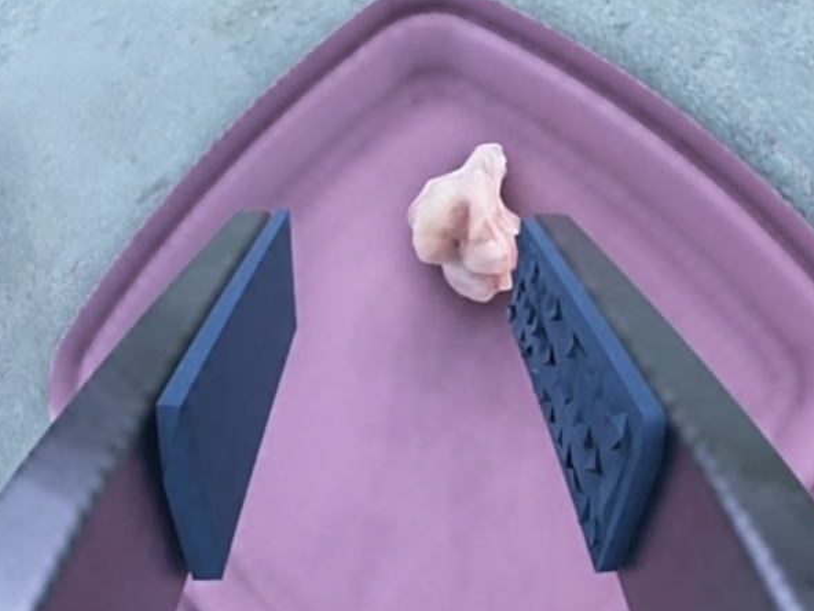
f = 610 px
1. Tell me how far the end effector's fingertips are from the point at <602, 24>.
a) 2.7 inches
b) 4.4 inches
b
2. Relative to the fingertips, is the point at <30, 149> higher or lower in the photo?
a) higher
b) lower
a
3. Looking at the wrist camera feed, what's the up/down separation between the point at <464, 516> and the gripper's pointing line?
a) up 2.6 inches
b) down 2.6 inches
b
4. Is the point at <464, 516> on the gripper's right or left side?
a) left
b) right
b
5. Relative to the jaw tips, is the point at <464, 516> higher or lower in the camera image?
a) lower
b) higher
a
